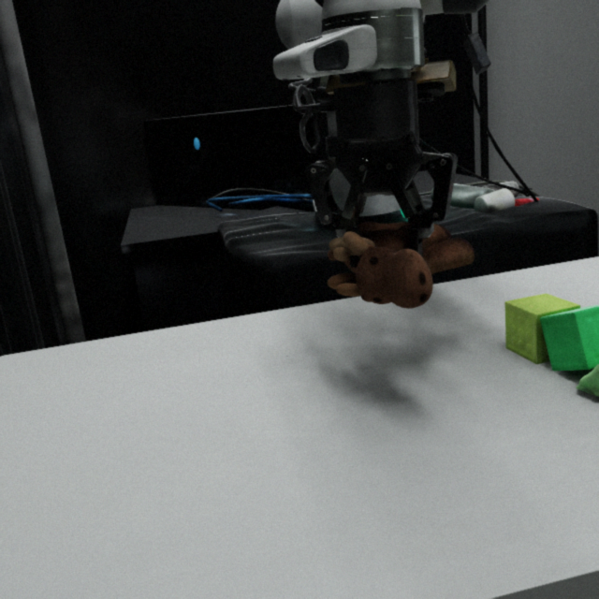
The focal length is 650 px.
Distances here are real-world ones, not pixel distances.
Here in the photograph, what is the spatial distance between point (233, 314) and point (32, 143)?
41.84 inches

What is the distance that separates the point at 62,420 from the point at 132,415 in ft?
0.238

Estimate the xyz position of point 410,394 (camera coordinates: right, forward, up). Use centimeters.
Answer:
(10.8, 63.6, -9.3)

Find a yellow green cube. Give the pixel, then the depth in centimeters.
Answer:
[523,323], 68.1 centimeters

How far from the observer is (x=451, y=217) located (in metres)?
1.178

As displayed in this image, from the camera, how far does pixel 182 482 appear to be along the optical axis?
527mm

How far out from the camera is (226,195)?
7.065ft

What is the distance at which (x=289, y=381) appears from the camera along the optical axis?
0.695 m

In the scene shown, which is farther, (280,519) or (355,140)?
(355,140)

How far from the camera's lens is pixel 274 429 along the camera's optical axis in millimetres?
597

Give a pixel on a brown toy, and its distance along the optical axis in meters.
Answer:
(389, 258), 0.560 meters

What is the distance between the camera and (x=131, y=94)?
92.39 inches

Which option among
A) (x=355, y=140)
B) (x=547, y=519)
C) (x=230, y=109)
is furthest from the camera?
(x=230, y=109)

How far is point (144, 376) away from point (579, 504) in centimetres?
48.0

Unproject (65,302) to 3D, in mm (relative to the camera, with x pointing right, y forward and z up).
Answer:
(-731, 2044, -10)

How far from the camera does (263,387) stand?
68.8 cm

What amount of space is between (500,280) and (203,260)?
1039mm

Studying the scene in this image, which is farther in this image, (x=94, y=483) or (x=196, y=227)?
(x=196, y=227)

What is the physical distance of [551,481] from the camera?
1.565 feet
